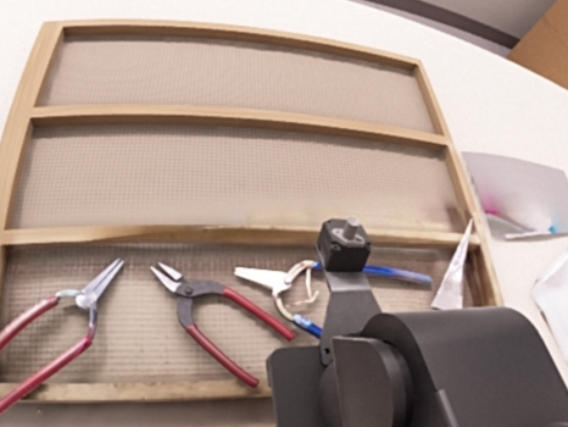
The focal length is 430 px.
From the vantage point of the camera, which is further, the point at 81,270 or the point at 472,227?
the point at 472,227

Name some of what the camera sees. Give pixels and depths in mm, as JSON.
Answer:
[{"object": "grey plastic bag", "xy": [525, 188], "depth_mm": 506}, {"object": "red handled pliers", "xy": [89, 301], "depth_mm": 302}]

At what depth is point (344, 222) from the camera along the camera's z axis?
258 millimetres

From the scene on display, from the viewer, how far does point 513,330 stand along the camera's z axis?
13.8 cm

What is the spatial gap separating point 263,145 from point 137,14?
0.261 meters

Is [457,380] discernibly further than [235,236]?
No

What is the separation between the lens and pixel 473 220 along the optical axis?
434 millimetres

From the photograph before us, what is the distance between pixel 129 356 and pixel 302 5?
509mm

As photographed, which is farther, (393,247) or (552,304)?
(552,304)

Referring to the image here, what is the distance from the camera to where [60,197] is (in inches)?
13.78

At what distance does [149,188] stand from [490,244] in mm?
365

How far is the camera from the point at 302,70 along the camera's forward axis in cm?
49.8

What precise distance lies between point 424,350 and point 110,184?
0.321 m

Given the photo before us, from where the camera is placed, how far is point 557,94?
2.277ft

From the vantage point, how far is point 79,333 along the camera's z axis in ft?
0.984

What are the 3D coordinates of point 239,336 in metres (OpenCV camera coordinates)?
(-0.036, 0.094, 0.329)

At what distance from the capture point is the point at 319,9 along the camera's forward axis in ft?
1.925

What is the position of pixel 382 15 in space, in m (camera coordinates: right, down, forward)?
(0.140, -0.315, 0.625)
